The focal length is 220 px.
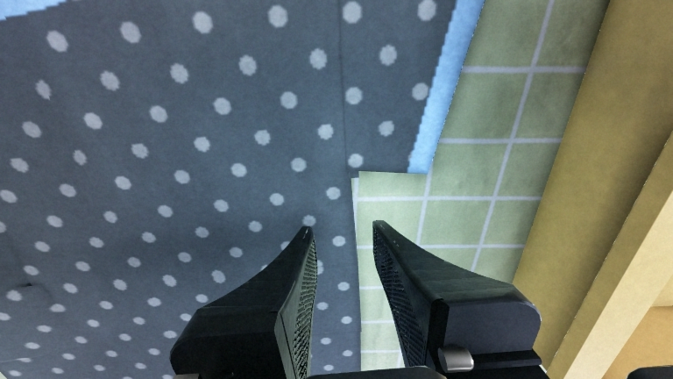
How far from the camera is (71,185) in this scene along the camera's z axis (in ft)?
0.431

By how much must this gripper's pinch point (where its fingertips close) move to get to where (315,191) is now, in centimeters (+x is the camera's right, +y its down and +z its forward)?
(-1.7, -2.5, 1.6)

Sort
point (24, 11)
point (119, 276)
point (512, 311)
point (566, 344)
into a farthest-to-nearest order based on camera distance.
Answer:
point (119, 276), point (566, 344), point (24, 11), point (512, 311)

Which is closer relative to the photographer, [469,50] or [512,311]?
[512,311]

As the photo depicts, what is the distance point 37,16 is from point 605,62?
27.7 cm

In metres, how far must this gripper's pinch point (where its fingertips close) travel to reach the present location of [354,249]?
0.038

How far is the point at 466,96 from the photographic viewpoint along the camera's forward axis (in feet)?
0.408

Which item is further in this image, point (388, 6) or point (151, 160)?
point (151, 160)

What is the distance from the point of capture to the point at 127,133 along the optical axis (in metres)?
0.121

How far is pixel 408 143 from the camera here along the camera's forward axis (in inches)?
5.04

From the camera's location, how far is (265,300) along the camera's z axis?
0.056 m

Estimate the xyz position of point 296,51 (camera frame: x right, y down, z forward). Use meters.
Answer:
(-0.020, -0.069, 0.110)

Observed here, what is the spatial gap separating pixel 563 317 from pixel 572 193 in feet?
0.256

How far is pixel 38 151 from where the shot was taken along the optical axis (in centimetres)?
12.3

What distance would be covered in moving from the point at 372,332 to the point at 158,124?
0.728ft

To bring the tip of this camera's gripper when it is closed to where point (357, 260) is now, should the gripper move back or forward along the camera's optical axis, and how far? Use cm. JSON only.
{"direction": "forward", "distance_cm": 3.8}

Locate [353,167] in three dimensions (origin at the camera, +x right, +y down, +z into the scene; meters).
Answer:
(0.010, -0.014, 0.132)

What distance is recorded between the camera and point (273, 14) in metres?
0.104

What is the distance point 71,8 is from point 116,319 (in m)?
0.205

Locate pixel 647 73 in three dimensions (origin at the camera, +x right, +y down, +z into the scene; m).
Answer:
(0.138, -0.051, 0.097)

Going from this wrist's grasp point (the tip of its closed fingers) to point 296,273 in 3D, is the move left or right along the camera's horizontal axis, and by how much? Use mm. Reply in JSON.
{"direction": "left", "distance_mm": 18}

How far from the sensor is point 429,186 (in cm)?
14.4

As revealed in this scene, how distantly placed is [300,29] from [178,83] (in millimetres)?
69

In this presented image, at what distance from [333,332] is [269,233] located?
108mm

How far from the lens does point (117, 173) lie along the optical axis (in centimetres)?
12.9

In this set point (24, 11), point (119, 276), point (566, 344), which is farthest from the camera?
point (119, 276)

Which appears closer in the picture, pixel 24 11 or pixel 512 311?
pixel 512 311
